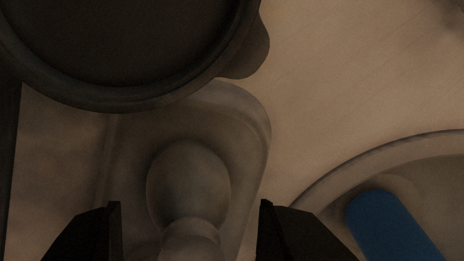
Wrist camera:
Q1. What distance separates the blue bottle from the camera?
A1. 20.5cm

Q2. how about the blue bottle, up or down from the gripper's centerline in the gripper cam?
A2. down

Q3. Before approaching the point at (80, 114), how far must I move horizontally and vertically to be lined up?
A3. left 4.0cm, up 1.6cm

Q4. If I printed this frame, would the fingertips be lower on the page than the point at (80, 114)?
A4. yep

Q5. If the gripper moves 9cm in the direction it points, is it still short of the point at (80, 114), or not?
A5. nope

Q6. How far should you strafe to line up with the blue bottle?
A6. right 9.7cm

